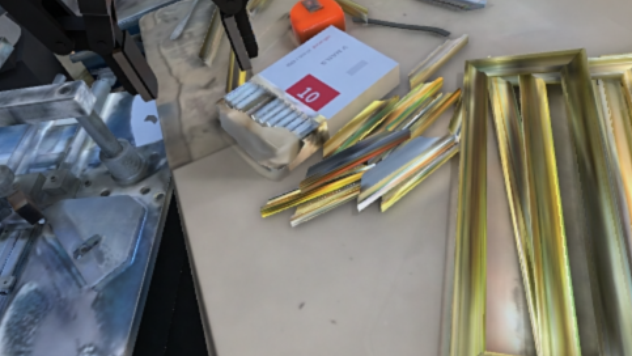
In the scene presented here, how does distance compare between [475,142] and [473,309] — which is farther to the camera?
[475,142]

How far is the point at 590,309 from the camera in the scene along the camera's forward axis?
0.342 meters

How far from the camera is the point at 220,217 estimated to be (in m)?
0.447

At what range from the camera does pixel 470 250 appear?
1.179 feet

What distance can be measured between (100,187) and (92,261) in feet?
0.362

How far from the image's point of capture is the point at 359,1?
62.9 centimetres

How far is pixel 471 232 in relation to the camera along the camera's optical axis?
0.368 meters

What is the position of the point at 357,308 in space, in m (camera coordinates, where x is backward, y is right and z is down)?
(-0.372, 0.034, 0.106)

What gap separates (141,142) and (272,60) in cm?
20.6

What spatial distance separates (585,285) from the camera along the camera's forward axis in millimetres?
352

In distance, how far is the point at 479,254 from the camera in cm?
35.4

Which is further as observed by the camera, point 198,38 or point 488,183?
point 198,38

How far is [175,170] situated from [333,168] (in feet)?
0.617

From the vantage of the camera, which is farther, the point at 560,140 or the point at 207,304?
the point at 560,140

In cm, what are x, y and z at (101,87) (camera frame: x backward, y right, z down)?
(-63.0, -31.4, -13.4)

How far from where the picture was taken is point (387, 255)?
394 millimetres

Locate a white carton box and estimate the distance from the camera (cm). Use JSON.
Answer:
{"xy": [327, 97], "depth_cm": 47.9}

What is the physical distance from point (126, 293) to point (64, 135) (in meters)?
0.292
